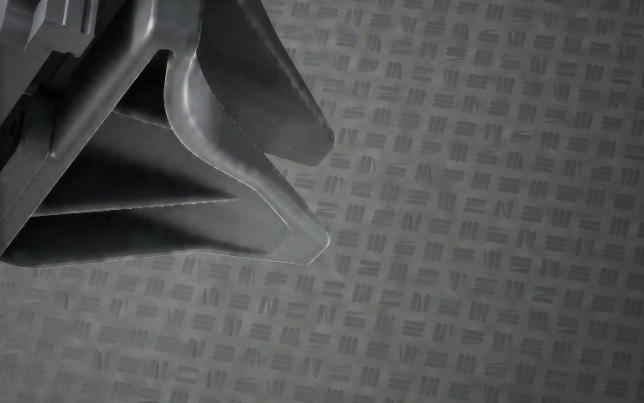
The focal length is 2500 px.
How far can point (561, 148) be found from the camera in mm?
718

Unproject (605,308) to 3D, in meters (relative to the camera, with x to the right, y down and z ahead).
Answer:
(0.078, 0.030, 0.689)

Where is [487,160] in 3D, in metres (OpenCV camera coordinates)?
(0.048, -0.012, 0.717)

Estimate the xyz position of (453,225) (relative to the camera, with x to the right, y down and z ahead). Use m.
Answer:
(0.037, 0.007, 0.707)

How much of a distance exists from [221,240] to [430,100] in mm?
178

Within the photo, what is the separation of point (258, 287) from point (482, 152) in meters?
0.077

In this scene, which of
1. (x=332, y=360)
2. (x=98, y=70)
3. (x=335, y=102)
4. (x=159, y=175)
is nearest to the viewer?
(x=98, y=70)

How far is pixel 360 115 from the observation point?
0.729 m

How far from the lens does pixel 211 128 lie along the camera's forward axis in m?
0.515

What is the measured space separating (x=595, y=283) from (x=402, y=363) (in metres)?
0.059

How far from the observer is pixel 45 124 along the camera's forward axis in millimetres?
504

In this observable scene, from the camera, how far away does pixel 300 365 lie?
68.7 cm

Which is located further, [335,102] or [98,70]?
[335,102]

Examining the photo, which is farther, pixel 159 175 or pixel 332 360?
pixel 332 360

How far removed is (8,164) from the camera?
508 millimetres

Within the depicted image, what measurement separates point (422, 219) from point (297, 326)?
0.159 feet

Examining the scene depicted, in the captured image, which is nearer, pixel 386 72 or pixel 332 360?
pixel 332 360

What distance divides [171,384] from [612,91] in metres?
0.156

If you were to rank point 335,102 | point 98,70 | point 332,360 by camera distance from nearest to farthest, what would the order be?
point 98,70, point 332,360, point 335,102

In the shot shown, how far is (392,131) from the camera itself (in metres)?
0.726

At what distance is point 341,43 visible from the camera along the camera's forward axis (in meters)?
0.744

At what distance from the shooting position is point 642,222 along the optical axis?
2.304ft

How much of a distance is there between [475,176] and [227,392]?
9.7cm
